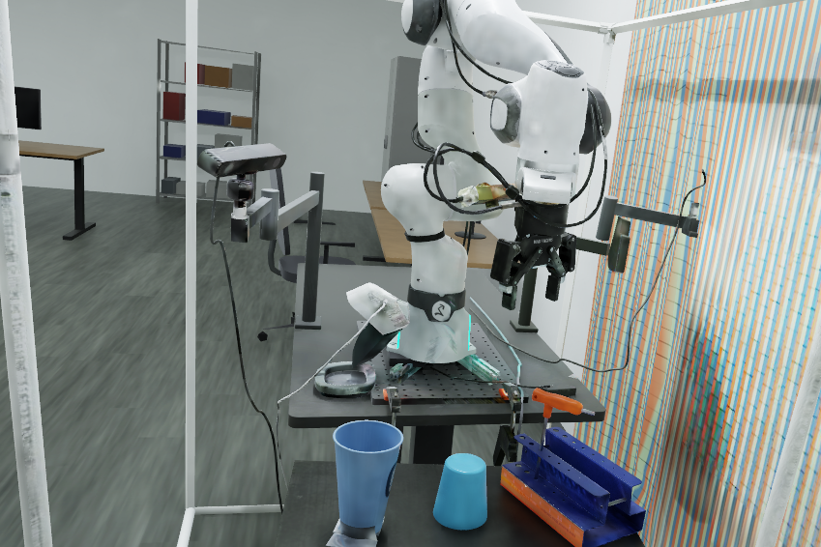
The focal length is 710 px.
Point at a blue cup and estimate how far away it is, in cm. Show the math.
Position in the image: (366, 475)
Edges: (346, 524), (372, 420)
Size in the image = √((372 - 346)² + (524 - 420)²) = 107 px
Actual size ≈ 13.6 cm
Distance from the camera = focal length × actual size / size in the image = 710 × 13.6 / 107 = 90.2 cm
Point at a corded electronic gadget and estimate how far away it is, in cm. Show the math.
Position in the image: (369, 335)
Edges: (344, 398), (384, 290)
Size in the image = √((384 - 344)² + (398 - 290)²) = 115 px
Actual size ≈ 21.4 cm
Distance from the camera = focal length × actual size / size in the image = 710 × 21.4 / 115 = 132.1 cm
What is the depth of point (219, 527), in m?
2.478
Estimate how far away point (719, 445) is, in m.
1.910
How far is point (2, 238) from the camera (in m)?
0.905
